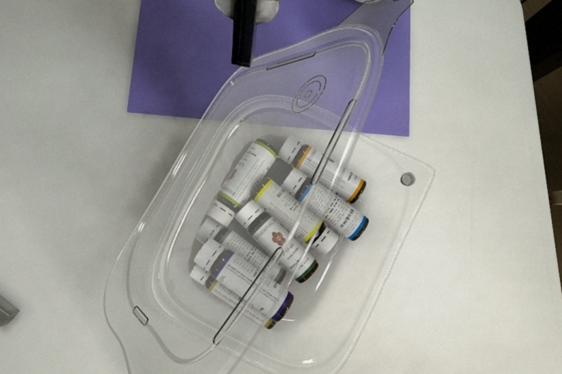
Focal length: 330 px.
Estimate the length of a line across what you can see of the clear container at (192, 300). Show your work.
Real span ≈ 16.8 cm
Edges: (177, 156), (393, 264)
Apparent span = √((393 - 177)² + (264 - 156)²) = 241 px
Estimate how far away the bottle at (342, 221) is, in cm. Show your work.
Real span ≈ 2.4 cm
Edges: (337, 230), (353, 207)
Apparent span = √((353 - 337)² + (230 - 207)²) = 28 px
Distance from the camera = focal length · real span / apparent span = 330 · 2.4 / 28 = 28.3 cm
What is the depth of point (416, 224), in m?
0.305
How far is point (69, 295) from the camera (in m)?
0.271
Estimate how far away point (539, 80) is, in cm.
118.4
